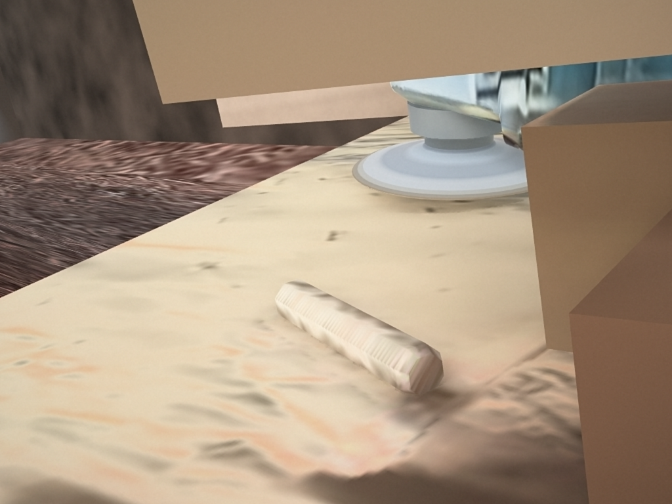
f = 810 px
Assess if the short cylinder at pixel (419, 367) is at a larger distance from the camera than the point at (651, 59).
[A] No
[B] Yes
A
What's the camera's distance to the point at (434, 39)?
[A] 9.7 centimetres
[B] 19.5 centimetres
A
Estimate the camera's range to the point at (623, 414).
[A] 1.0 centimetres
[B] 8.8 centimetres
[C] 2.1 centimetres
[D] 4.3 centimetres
B
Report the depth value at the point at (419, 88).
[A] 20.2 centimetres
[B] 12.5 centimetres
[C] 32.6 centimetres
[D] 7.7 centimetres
C
